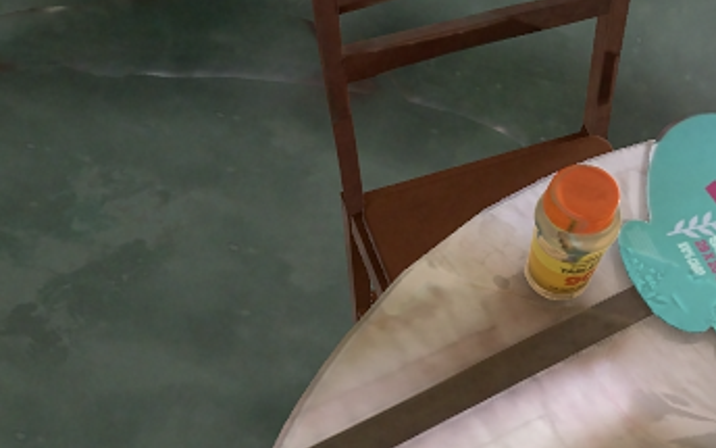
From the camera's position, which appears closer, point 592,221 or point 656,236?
point 592,221

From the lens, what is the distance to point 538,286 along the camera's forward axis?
2.158 ft

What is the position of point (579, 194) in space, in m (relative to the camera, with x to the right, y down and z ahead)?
(0.145, -0.019, 0.586)

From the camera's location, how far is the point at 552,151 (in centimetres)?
119.7

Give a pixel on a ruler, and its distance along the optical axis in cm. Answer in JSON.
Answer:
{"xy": [452, 403], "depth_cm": 62.4}

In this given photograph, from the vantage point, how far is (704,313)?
65.2 centimetres

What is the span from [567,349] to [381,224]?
0.52 m

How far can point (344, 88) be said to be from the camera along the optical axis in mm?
1023

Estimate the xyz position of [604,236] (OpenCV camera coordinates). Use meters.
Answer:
(0.163, 0.008, 0.590)

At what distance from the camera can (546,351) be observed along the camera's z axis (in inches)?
25.32

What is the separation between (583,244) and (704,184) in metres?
0.19

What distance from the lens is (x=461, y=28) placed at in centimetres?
102.3

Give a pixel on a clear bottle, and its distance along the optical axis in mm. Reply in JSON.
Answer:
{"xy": [550, 259], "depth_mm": 618}

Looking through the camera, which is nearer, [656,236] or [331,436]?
[331,436]

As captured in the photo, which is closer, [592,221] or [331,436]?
[592,221]

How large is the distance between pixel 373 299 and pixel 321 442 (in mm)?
804

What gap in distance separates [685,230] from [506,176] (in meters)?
0.49

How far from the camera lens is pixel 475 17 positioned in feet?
3.38

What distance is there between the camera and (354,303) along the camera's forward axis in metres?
1.39

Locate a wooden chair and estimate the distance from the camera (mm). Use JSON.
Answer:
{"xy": [384, 213], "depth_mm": 1151}
